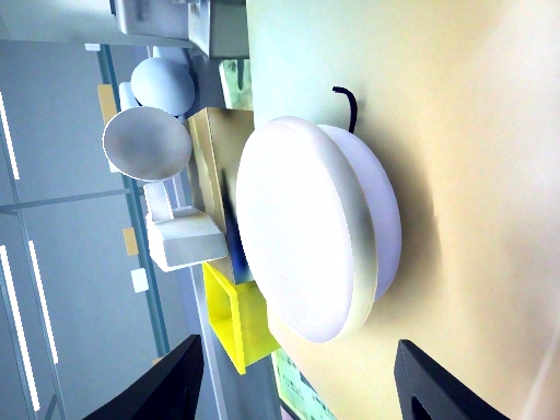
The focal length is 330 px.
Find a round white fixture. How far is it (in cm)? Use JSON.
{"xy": [292, 242], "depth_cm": 15.6}
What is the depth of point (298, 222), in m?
0.15
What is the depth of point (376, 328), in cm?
17.7
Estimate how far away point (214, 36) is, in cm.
31.4
